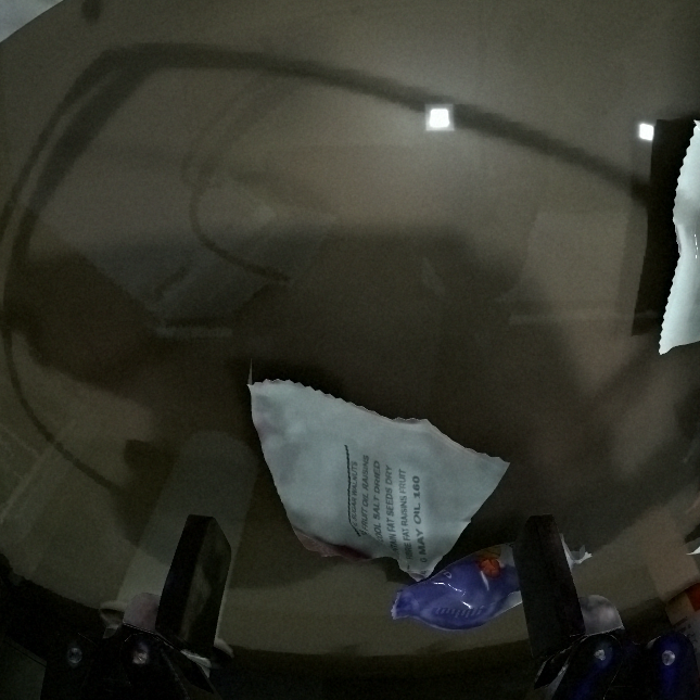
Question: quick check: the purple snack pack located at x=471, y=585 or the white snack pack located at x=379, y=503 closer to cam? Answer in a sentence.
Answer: That would be the white snack pack.

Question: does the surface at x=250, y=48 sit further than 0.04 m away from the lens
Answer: yep

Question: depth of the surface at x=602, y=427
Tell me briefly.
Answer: Roughly 0.120 m.

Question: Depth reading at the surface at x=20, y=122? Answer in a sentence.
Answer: The depth is 0.072 m.

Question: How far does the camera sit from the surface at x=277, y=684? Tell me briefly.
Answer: About 0.359 m.

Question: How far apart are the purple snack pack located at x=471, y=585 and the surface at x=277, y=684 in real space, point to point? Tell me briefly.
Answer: approx 0.430 m

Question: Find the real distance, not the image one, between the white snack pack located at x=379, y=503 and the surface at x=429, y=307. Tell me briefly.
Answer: Approximately 0.053 m.

